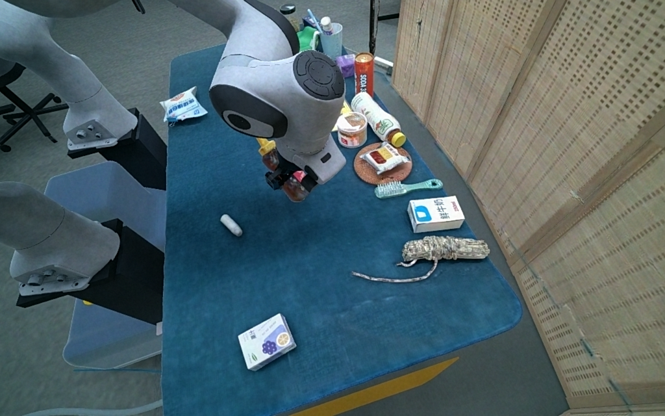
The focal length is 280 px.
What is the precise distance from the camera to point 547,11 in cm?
90.4

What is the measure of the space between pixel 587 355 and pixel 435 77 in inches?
55.98

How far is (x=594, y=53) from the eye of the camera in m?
0.783

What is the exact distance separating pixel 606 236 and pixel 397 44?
5.392 ft

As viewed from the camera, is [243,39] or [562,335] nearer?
[243,39]

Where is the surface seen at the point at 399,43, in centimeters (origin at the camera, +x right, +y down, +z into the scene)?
(44.3, -109.0, 189.1)

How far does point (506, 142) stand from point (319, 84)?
3.813ft

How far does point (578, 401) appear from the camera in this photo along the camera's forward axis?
3.217ft

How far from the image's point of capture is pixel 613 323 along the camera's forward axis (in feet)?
2.718

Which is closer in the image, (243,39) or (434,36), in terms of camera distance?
(243,39)

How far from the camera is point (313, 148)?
45.3cm

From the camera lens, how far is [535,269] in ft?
3.779

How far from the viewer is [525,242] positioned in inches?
46.51

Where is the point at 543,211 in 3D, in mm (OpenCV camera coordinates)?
(789, 13, 1065)

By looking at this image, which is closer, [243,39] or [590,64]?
[243,39]

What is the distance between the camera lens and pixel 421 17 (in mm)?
1580

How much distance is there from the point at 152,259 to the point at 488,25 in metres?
1.492
